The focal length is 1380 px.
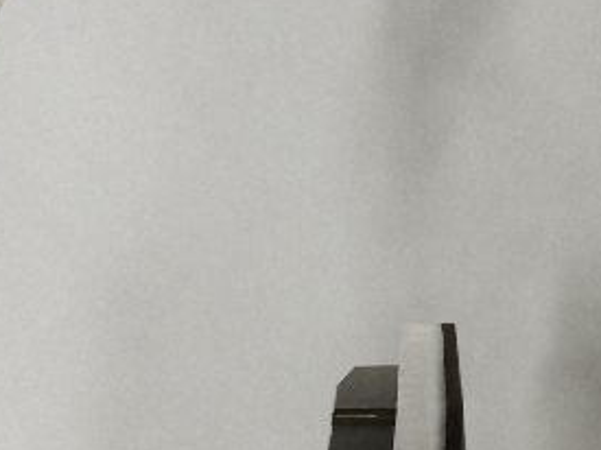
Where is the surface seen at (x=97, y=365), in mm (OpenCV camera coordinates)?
(-32, 22, 222)

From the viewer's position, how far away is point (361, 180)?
0.204 meters

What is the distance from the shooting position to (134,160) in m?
0.209

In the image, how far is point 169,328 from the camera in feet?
0.715

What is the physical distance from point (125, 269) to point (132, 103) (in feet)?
0.088

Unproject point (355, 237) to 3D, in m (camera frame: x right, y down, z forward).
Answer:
(0.008, 0.002, 0.208)

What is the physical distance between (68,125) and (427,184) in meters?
0.054

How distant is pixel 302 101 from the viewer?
201mm

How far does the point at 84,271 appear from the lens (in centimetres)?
21.6

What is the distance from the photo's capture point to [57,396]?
22.5 cm

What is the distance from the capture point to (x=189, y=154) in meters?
0.207

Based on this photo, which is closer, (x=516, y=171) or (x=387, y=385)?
(x=387, y=385)

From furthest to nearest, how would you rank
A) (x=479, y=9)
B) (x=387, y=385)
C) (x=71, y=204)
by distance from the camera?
(x=71, y=204), (x=479, y=9), (x=387, y=385)

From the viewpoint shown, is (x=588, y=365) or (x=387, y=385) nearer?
(x=387, y=385)

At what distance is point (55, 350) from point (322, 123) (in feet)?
0.190

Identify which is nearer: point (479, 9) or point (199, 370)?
point (479, 9)

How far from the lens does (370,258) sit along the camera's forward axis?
0.684 ft

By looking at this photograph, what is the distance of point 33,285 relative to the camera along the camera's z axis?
21.9cm

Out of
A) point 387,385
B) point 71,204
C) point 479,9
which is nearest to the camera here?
point 387,385

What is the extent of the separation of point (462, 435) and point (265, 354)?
8.7 cm

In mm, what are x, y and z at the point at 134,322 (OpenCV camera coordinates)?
(-26, 15, 218)

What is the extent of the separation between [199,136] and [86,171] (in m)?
0.019

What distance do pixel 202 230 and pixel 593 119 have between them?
0.200 ft
